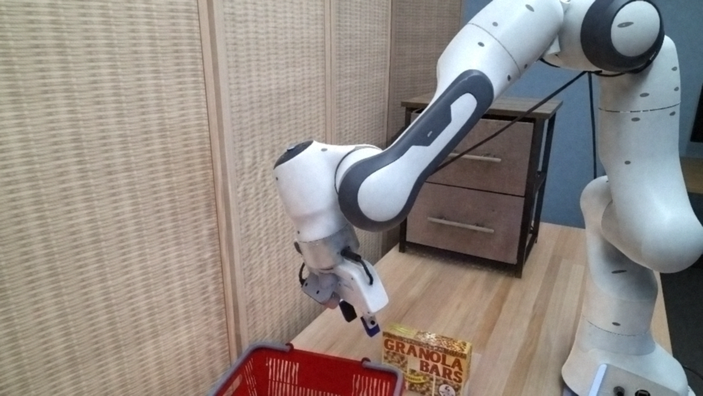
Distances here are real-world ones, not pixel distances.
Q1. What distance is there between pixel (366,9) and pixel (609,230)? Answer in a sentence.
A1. The direct distance between pixel (366,9) and pixel (609,230) works out to 86.1 cm.

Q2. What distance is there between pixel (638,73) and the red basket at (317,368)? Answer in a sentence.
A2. The direct distance between pixel (638,73) and the red basket at (317,368) works out to 66.9 cm.

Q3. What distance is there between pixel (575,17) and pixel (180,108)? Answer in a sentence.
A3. The direct distance between pixel (575,17) and pixel (180,108) works out to 60.2 cm.

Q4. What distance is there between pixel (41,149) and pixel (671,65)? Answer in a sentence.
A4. The direct distance between pixel (41,149) and pixel (671,65) works out to 88.7 cm.

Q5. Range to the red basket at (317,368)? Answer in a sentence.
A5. The distance between the lens and the red basket at (317,368) is 82.3 cm.

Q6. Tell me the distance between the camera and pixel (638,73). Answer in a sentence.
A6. Pixel (638,73) lies at roughly 66.7 cm from the camera.

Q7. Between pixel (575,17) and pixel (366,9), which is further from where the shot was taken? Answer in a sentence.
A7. In this photo, of pixel (366,9) and pixel (575,17), the more distant one is pixel (366,9).

